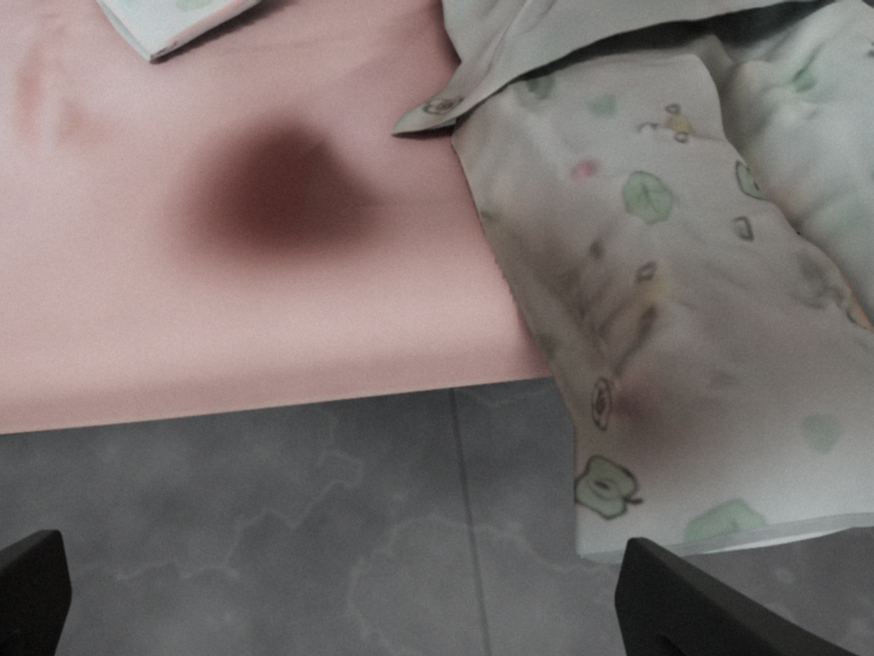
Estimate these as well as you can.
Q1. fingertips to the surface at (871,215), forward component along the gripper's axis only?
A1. 11.0 cm

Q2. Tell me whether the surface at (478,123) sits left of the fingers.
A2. Nope

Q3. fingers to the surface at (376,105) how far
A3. 22.5 cm

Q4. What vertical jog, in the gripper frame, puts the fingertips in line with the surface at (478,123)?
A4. Up: 4.7 cm

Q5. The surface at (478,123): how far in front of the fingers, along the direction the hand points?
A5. 17.9 cm

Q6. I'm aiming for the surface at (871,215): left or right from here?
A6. Right

